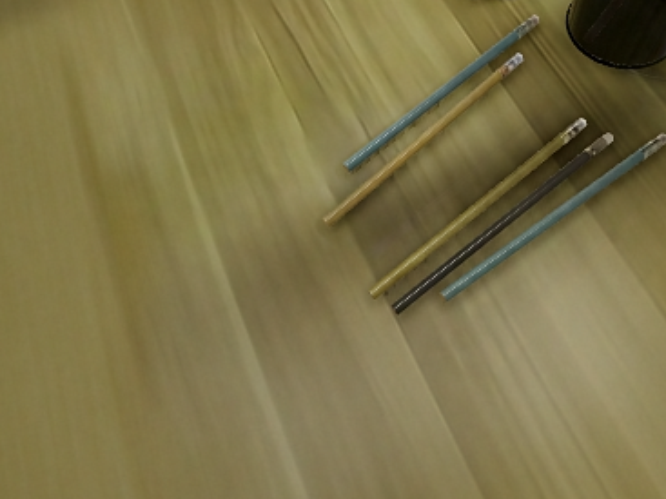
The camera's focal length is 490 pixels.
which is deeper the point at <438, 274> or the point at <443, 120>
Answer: The point at <443, 120>
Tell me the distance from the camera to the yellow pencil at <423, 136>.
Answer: Roughly 0.326 m
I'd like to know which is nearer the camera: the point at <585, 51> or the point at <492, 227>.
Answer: The point at <492, 227>
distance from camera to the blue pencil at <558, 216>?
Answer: Roughly 0.284 m
